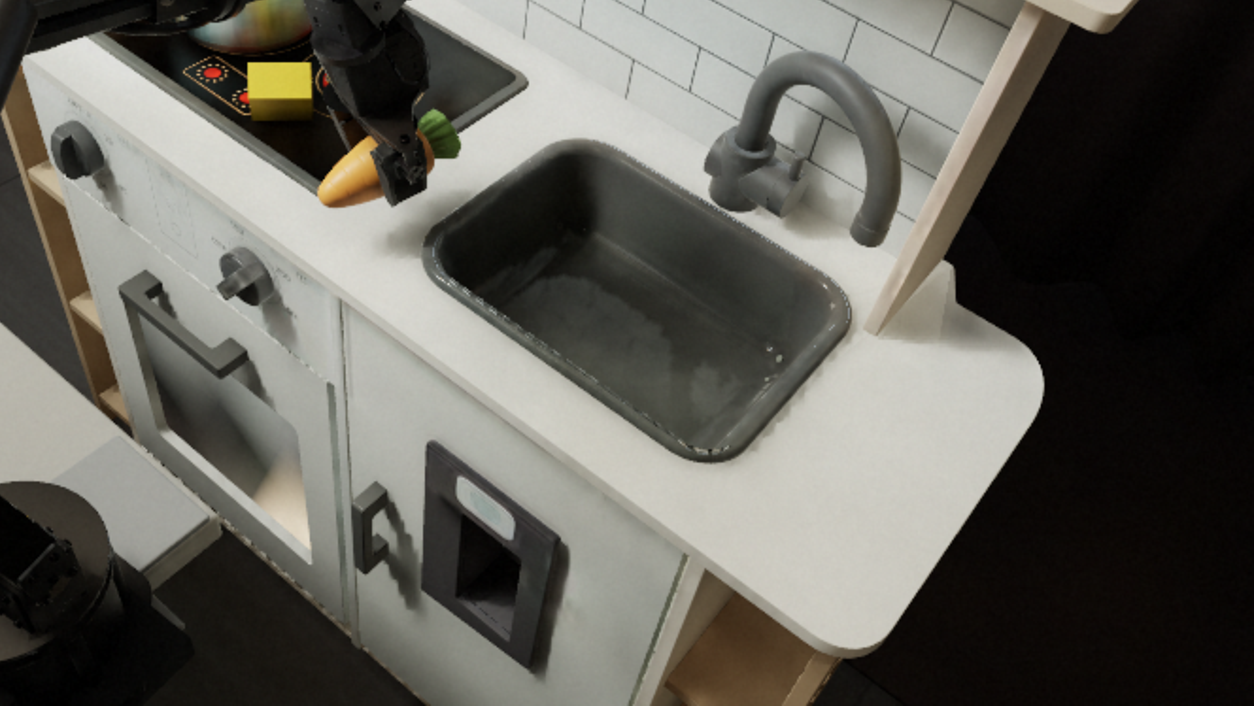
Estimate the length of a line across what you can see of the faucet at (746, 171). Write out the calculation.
Physical span ≈ 4.9 cm
Endpoints: (710, 151), (773, 186)
Span in pixels = √((773 − 710)² + (186 − 151)²) = 72 px
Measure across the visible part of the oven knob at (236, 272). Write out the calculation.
Physical span ≈ 4.0 cm
Endpoints: (224, 253), (258, 303)
Span in pixels = √((258 − 224)² + (303 − 253)²) = 60 px
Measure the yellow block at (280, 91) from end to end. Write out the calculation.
Physical span ≈ 4.1 cm
Endpoints: (249, 91), (313, 91)
Span in pixels = 313 − 249 = 64 px
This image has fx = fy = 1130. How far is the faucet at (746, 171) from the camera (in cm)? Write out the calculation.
Depth = focal length × physical span ÷ span in pixels = 1130 × 4.9 ÷ 72 = 76.9 cm
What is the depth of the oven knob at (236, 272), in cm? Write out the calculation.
Depth = focal length × physical span ÷ span in pixels = 1130 × 4.0 ÷ 60 = 75.3 cm
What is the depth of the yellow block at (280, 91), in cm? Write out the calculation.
Depth = focal length × physical span ÷ span in pixels = 1130 × 4.1 ÷ 64 = 72.4 cm
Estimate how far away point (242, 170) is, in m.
0.732
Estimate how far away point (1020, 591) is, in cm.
123.1
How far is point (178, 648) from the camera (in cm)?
61.8
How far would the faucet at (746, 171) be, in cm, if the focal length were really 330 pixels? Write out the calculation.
Depth = focal length × physical span ÷ span in pixels = 330 × 4.9 ÷ 72 = 22.5 cm
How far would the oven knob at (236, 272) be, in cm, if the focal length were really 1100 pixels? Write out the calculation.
Depth = focal length × physical span ÷ span in pixels = 1100 × 4.0 ÷ 60 = 73.3 cm
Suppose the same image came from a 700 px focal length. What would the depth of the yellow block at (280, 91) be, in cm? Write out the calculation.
Depth = focal length × physical span ÷ span in pixels = 700 × 4.1 ÷ 64 = 44.8 cm
